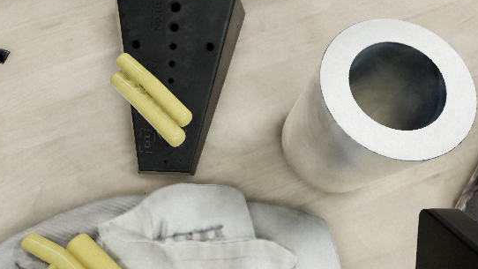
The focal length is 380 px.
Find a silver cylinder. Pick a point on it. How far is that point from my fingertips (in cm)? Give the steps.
Where the fingertips would meet: at (202, 225), depth ~ 8.8 cm
Silver cylinder: at (389, 104), depth ~ 31.8 cm
Forward = object depth - fingertip depth = 31.8 - 8.8 = 23.0 cm
Right of the fingertips ~ 15.0 cm
Down from the fingertips ~ -1.7 cm
Straight-line distance = sqrt(forward**2 + right**2 + down**2) = sqrt(23.0**2 + 15.0**2 + (-1.7)**2) = 27.5 cm
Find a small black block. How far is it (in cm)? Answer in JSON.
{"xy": [1, 56], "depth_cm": 42.1}
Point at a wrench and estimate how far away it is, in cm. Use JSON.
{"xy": [83, 248], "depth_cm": 31.3}
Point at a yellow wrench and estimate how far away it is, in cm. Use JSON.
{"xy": [152, 110], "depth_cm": 27.7}
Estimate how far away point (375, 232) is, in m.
0.353
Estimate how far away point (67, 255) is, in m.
0.310
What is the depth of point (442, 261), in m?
0.066
